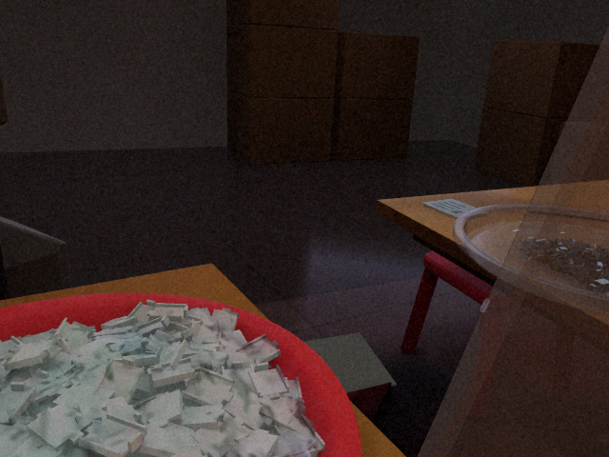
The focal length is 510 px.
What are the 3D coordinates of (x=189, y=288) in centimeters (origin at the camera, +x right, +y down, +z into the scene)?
(-8.3, 4.3, 37.2)

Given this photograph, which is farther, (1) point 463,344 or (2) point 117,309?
(1) point 463,344

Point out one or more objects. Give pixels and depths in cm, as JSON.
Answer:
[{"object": "white plastic bracket", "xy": [269, 386], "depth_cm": 22.4}]

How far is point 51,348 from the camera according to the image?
0.714ft

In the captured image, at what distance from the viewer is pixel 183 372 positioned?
0.711 feet

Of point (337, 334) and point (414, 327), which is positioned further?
point (337, 334)

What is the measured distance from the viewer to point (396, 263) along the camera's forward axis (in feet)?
5.847

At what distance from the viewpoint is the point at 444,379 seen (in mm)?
1157

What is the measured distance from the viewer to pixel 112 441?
17.6 cm

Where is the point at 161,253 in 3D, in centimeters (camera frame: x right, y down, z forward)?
(-49.2, 8.7, 177.5)

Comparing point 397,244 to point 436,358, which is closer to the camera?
point 436,358

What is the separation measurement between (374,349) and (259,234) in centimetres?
85.6

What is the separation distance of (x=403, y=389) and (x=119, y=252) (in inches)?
43.53

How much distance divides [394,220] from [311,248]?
1300mm

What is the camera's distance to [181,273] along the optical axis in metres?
0.394

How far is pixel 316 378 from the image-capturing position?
0.789 feet

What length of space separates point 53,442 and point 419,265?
1.673m

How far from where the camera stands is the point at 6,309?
28.8cm
